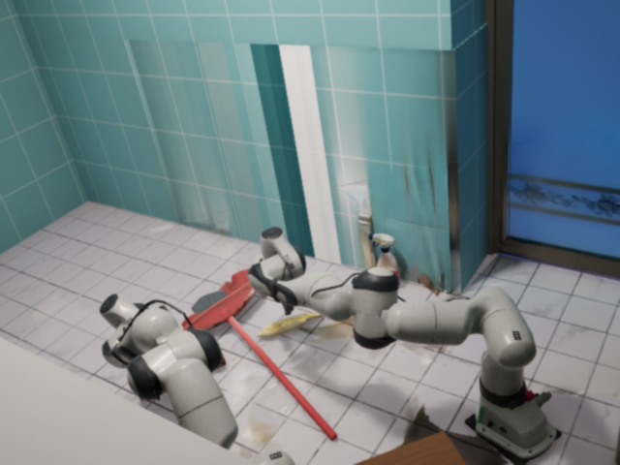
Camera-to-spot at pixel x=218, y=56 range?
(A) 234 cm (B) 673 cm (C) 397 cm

A

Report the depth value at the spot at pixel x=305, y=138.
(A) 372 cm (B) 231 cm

B

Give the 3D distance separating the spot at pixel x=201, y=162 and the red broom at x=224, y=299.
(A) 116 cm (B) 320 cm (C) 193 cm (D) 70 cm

D

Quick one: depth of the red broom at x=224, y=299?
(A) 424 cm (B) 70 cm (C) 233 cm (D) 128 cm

C

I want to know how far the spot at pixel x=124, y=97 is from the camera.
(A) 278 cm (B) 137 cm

A

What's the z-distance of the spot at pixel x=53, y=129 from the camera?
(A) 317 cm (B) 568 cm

A

